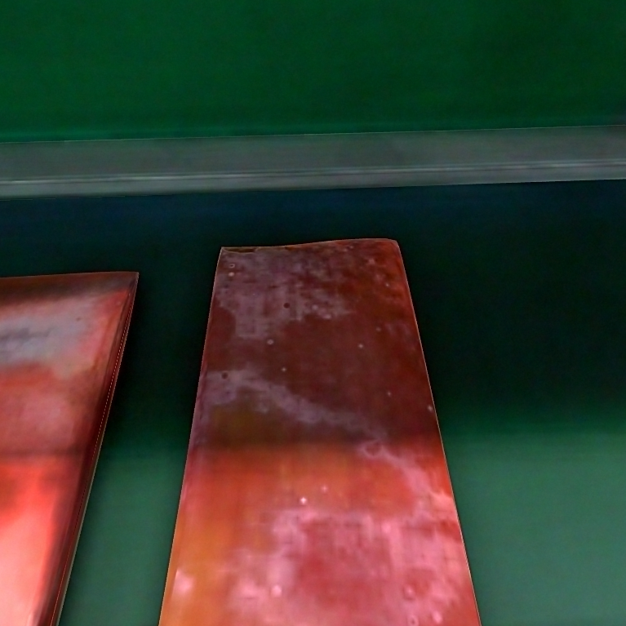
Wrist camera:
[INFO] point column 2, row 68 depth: 0.241 m.
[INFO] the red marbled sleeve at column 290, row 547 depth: 0.126 m.
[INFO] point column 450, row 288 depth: 0.212 m.
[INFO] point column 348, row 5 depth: 0.228 m.
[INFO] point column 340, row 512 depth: 0.132 m.
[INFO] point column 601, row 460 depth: 0.164 m.
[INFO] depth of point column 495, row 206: 0.249 m.
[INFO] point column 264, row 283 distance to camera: 0.185 m.
